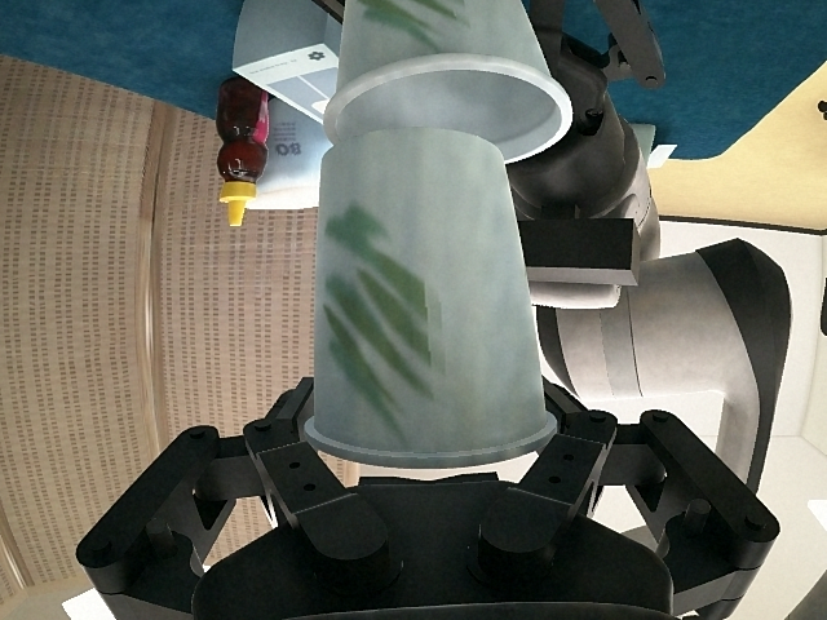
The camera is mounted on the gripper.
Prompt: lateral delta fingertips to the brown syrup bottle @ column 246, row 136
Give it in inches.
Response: 6.8in left

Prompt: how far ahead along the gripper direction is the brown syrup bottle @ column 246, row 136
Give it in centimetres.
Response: roughly 26.1cm

